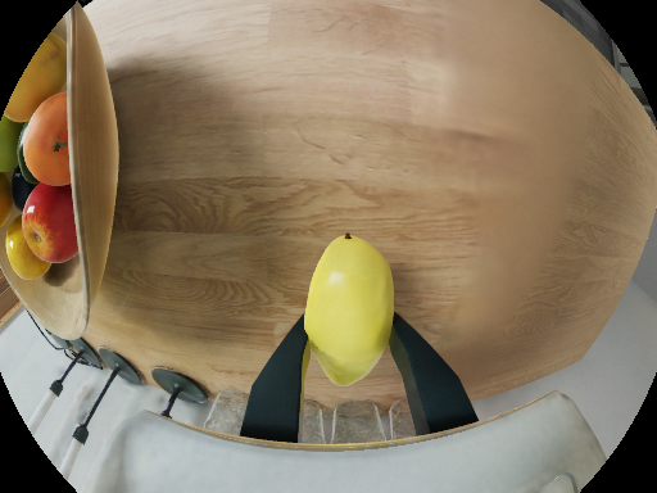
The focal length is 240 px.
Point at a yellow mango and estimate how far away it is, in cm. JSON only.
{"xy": [345, 274], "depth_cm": 11.9}
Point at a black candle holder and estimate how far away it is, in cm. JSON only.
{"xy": [122, 365], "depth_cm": 31.2}
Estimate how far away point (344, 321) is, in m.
0.118
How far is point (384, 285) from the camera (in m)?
0.125
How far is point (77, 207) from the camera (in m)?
0.070
